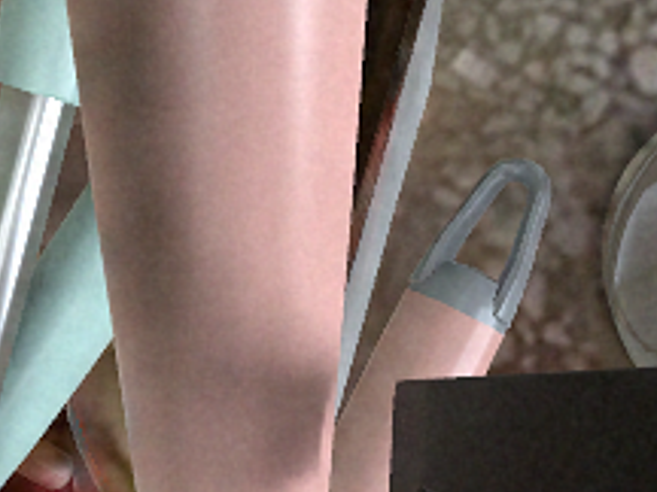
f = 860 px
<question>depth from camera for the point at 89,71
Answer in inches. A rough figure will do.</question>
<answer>About 3 inches.</answer>
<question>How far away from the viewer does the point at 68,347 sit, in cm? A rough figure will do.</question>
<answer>About 19 centimeters.</answer>
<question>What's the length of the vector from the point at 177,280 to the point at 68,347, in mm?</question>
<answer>About 127 millimeters.</answer>
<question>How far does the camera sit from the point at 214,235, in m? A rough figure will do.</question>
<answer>About 0.07 meters.</answer>
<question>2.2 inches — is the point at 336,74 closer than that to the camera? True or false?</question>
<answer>False.</answer>
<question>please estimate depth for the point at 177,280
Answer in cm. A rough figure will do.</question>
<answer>About 8 centimeters.</answer>
